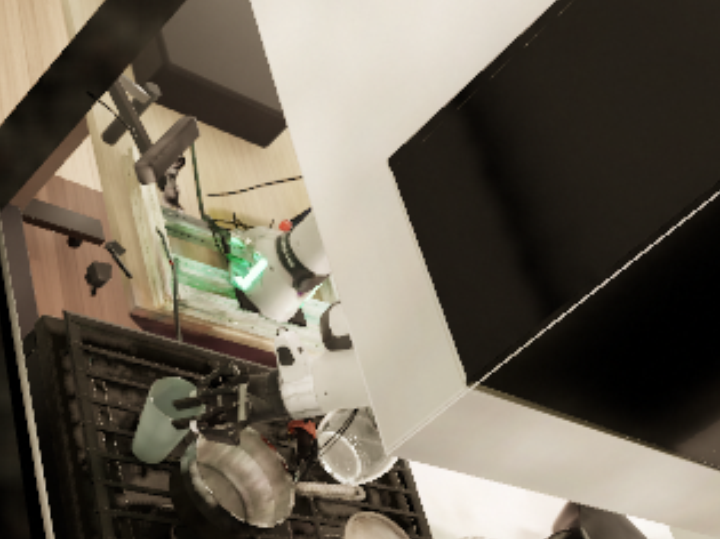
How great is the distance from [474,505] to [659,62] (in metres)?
1.580

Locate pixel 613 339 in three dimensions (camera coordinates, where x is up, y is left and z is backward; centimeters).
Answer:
(-7.3, -26.6, -137.5)

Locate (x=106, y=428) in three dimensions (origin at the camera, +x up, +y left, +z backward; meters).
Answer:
(-0.247, 0.390, -2.096)

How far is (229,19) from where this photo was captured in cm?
317.7

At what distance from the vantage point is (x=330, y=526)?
2.327m

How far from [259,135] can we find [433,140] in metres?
1.621

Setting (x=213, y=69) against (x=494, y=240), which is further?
(x=213, y=69)

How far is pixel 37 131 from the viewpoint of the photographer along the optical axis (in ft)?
7.077

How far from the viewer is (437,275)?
1446 millimetres

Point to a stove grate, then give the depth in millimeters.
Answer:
(97, 473), 2026 millimeters

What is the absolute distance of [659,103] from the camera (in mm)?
1284

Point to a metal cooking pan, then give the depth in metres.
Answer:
(245,505), 2.194 metres

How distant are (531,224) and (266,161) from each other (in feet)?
5.935

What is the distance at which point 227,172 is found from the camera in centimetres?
297.4

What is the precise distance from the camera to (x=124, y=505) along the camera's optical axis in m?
2.083

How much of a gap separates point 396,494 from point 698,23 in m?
1.470

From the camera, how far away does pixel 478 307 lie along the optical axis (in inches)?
54.58
